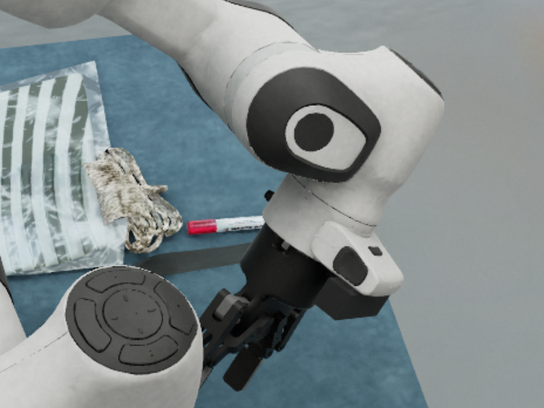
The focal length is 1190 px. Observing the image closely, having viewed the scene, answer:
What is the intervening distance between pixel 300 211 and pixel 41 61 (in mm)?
695

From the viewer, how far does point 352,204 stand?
0.978 metres

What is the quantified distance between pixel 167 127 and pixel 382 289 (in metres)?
0.610

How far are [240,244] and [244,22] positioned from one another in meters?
0.467

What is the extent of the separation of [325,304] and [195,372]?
314 mm

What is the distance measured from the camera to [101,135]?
149.4 cm

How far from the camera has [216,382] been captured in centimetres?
128.6

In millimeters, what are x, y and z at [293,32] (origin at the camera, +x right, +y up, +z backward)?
(18, 141, -986)

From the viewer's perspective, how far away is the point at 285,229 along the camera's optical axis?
989 millimetres

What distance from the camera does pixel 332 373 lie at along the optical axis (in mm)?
1305

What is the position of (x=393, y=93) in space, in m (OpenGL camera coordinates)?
(0.097, 0.089, -0.950)

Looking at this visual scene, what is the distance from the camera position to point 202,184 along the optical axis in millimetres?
1465

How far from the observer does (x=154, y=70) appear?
1585 mm

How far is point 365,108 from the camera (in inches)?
36.87

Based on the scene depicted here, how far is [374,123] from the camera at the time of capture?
94.2cm

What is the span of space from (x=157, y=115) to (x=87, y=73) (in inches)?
4.31

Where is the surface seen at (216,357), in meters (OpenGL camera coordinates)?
(-0.045, -0.127, -1.002)
